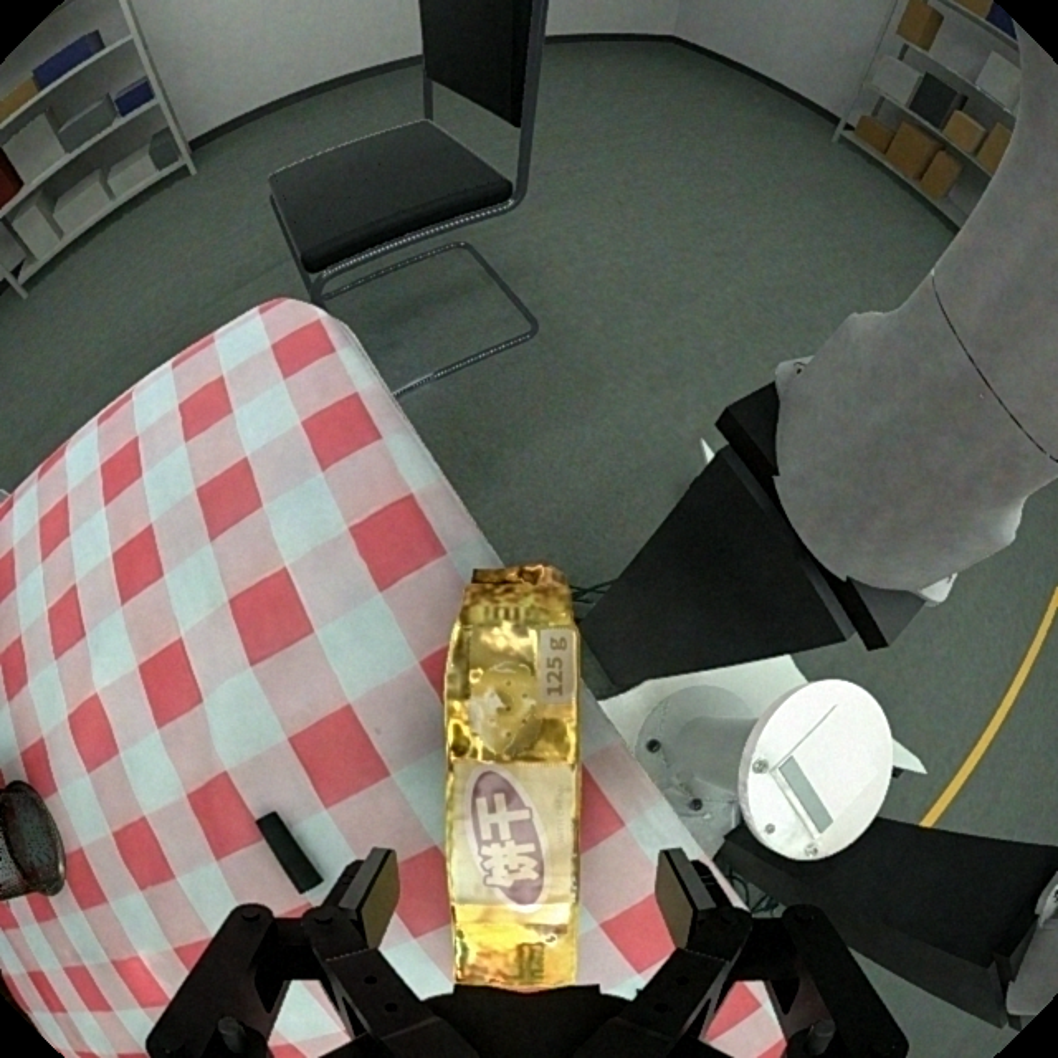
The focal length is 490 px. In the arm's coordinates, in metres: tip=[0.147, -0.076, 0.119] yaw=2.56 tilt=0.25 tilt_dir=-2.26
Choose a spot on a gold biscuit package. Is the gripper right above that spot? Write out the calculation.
Gold biscuit package: pixel (508, 852)
Spot straight below the gripper: (526, 848)
Error right in the picture ≈ -0.007 m
Error up in the picture ≈ -0.001 m
Picture right, in the arm's axes = (cos(yaw), sin(yaw)) = (cos(2.56), sin(2.56)) = (-0.836, 0.549)
Picture up, in the arm's axes = (-sin(yaw), cos(yaw)) = (-0.549, -0.836)
Move = error right × picture right + error up × picture up = -0.007 × (-0.836, 0.549) + (-0.001) × (-0.549, -0.836) = (0.006, -0.003) m
New position = tip + move = (0.147, -0.076) + (0.006, -0.003) = (0.153, -0.079) m
Distance to move = √(0.006² + (-0.003)²) = 0.007 m
Lined up (within 0.02 m)? 0.007 < 0.02, so yes
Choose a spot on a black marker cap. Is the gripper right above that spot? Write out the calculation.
Black marker cap: pixel (291, 850)
Spot straight below the gripper: (526, 848)
Error right in the picture ≈ -0.114 m
Error up in the picture ≈ -0.025 m
Picture right, in the arm's axes = (cos(yaw), sin(yaw)) = (cos(2.56), sin(2.56)) = (-0.836, 0.549)
Picture up, in the arm's axes = (-sin(yaw), cos(yaw)) = (-0.549, -0.836)
Move = error right × picture right + error up × picture up = -0.114 × (-0.836, 0.549) + (-0.025) × (-0.549, -0.836) = (0.109, -0.042) m
New position = tip + move = (0.147, -0.076) + (0.109, -0.042) = (0.256, -0.118) m
Distance to move = √(0.109² + (-0.042)²) = 0.117 m
Lined up (within 0.02 m)? 0.117 ≥ 0.02, so no
